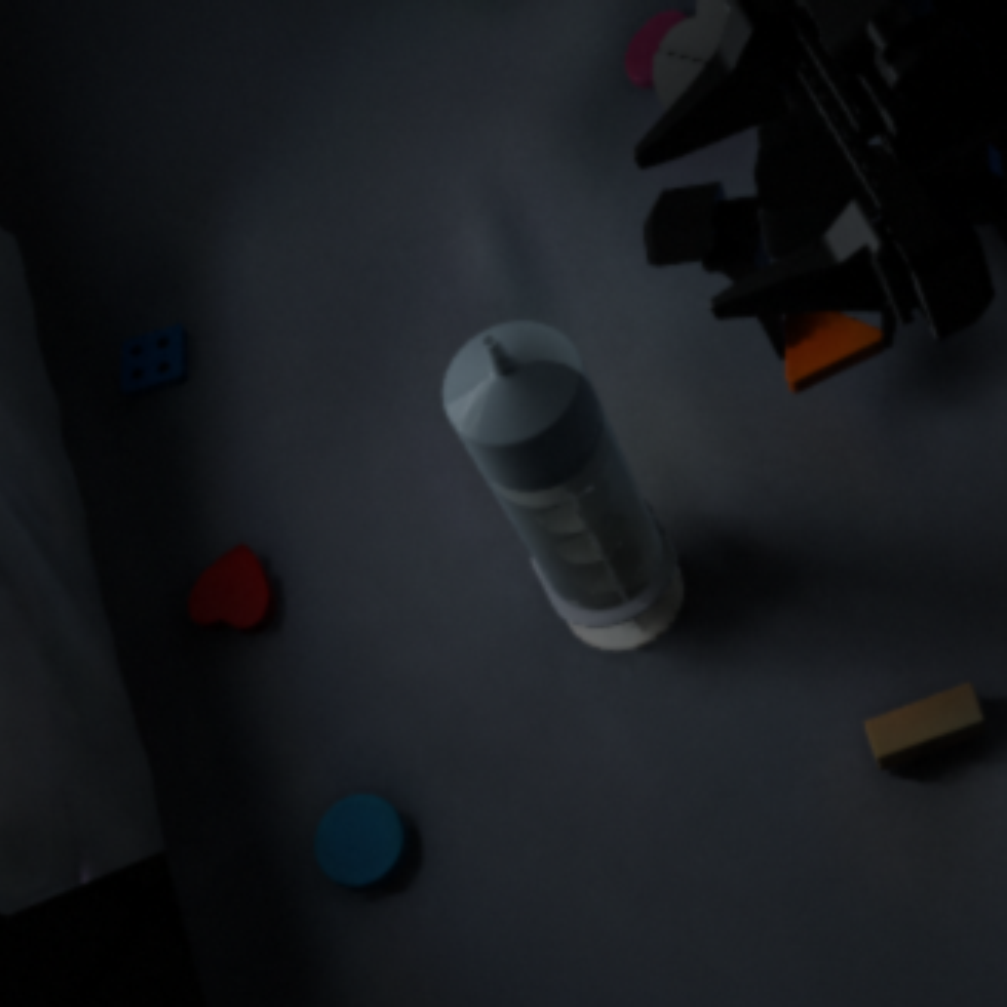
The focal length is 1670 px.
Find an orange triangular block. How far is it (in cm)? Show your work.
Position in the image: (811, 337)
Edge pixels: (785, 352), (880, 352)
Size in the image = 880 - 785 = 95 px
True size ≈ 5.3 cm
Distance = focal length · true size / size in the image = 1670 · 5.3 / 95 = 93.2 cm
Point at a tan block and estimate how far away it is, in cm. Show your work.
Position in the image: (909, 728)
Edge pixels: (872, 745), (978, 707)
Size in the image = √((978 - 872)² + (745 - 707)²) = 113 px
True size ≈ 5.7 cm
Distance = focal length · true size / size in the image = 1670 · 5.7 / 113 = 84.2 cm
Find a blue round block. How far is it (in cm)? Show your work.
Position in the image: (355, 851)
Edge pixels: (328, 877), (395, 809)
Size in the image = √((395 - 328)² + (877 - 809)²) = 95 px
True size ≈ 5.4 cm
Distance = focal length · true size / size in the image = 1670 · 5.4 / 95 = 94.9 cm
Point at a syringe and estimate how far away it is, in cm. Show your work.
Position in the image: (534, 472)
Edge pixels: (508, 515), (624, 457)
Size in the image = √((624 - 508)² + (515 - 457)²) = 130 px
True size ≈ 6.5 cm
Distance = focal length · true size / size in the image = 1670 · 6.5 / 130 = 83.5 cm
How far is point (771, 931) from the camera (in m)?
0.87
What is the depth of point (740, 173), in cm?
108.1
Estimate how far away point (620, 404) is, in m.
1.04
